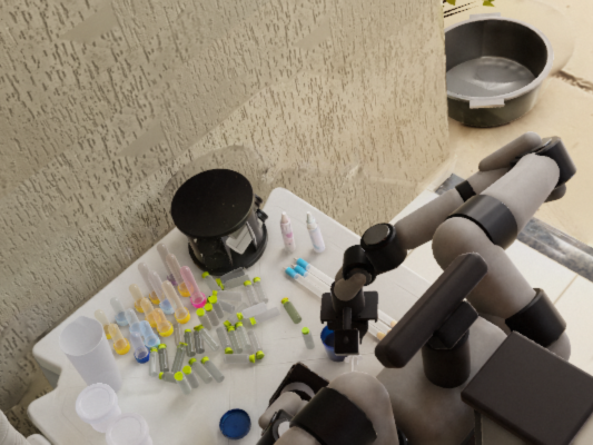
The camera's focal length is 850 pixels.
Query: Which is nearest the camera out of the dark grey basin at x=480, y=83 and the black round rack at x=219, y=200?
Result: black round rack
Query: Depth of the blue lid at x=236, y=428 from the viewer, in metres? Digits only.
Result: 1.6
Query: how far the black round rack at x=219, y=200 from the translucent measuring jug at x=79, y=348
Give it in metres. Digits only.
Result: 0.4
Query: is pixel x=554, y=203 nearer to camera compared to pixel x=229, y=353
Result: No
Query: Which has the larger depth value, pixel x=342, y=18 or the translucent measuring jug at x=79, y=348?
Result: pixel x=342, y=18
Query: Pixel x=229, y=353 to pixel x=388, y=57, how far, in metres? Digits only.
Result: 1.0
